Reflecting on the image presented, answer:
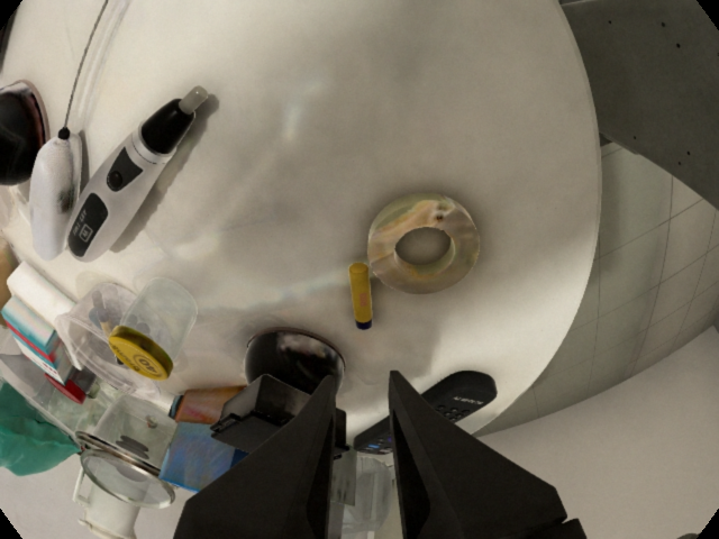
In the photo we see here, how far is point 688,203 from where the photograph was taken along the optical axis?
72.9 cm

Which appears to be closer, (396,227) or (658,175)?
(396,227)

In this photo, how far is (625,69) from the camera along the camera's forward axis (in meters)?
0.166

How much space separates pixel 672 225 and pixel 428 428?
5.352 ft

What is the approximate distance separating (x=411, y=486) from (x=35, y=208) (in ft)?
0.747

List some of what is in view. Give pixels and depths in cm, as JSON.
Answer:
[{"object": "white milk frother", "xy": [61, 181], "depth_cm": 9.2}, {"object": "yellow battery", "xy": [362, 312], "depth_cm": 15.2}, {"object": "marbled ring", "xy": [464, 247], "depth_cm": 12.4}]

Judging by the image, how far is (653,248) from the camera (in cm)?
90.4

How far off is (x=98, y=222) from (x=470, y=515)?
0.531 feet

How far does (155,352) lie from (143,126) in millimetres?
110

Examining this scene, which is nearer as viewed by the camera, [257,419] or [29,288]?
[257,419]

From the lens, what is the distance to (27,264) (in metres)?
0.160

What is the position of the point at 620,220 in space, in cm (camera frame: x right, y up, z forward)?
(103.7, 19.4, 84.8)

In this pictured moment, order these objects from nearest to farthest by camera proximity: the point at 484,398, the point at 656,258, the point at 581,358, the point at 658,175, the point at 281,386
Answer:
the point at 281,386, the point at 484,398, the point at 658,175, the point at 656,258, the point at 581,358

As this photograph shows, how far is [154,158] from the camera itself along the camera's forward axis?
0.090 meters

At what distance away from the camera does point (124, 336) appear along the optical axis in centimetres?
11.8

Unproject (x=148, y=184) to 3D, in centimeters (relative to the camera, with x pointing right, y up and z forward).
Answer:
(-9.0, 3.6, 10.1)

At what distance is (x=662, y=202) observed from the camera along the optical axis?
761 millimetres

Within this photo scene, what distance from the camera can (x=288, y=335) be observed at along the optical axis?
0.174 m
